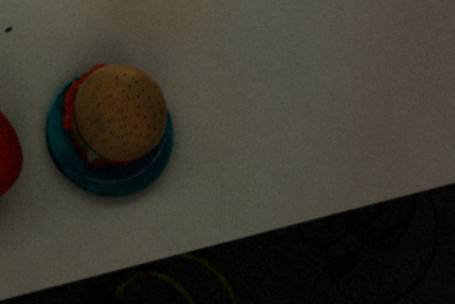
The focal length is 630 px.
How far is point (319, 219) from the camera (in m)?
1.38
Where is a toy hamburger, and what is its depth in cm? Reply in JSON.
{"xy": [113, 131], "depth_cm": 43.2}
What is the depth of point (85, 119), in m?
0.43
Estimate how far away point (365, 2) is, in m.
0.56
